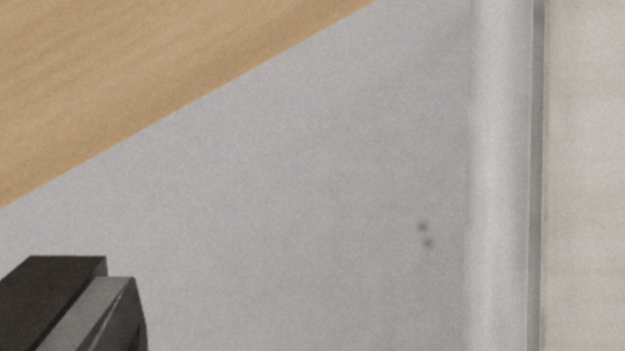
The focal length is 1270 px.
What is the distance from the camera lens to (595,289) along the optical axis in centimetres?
13.7

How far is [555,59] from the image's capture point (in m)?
0.14

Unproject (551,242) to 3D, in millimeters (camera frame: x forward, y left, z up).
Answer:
(138, -26, -7)

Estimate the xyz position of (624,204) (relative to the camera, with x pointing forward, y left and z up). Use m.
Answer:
(0.137, -0.034, -0.003)

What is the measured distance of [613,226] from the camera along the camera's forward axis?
0.14m

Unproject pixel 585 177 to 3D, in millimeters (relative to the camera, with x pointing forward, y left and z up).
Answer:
(138, -30, 0)

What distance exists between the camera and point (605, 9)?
0.457 ft

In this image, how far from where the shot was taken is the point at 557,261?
13.7 cm

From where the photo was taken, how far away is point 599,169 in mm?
138

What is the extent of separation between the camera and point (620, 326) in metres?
0.14

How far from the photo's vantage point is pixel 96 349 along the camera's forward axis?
6.5cm

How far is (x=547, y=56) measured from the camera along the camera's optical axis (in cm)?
14.0
